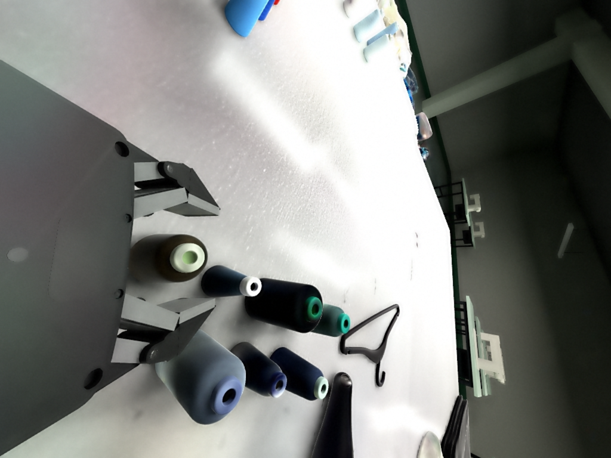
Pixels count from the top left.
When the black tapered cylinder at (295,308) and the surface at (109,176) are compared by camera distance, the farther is the black tapered cylinder at (295,308).
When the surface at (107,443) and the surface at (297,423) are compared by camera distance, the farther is the surface at (297,423).
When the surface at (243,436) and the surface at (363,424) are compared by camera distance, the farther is the surface at (363,424).
